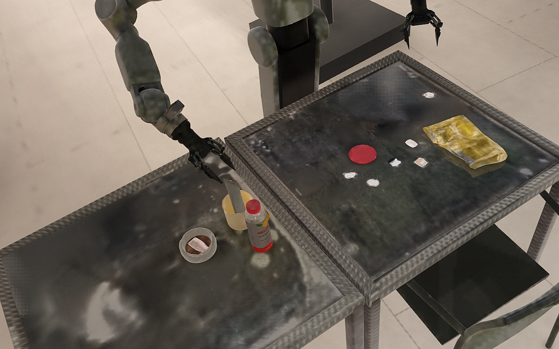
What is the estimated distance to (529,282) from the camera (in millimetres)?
1591

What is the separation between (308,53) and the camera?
6.045ft

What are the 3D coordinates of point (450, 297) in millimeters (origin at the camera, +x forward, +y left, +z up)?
(1585, -530, -380)

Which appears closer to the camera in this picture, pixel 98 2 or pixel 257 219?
pixel 257 219

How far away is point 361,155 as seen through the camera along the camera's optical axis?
1674 mm

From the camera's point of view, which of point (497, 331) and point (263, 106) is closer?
point (497, 331)

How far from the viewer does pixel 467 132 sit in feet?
5.519

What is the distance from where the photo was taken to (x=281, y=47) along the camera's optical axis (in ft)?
5.861

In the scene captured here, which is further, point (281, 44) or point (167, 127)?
point (281, 44)

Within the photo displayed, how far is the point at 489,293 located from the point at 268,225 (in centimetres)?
73.8

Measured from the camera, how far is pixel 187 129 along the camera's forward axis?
145.9 cm

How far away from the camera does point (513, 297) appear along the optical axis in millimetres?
1573

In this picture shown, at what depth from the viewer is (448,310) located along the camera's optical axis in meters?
1.557

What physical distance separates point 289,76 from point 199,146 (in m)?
0.565

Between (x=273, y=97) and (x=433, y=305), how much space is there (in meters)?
0.977

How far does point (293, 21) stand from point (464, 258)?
3.155 ft

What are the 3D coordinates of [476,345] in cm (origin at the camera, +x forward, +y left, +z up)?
(141.2, -54.3, -47.2)
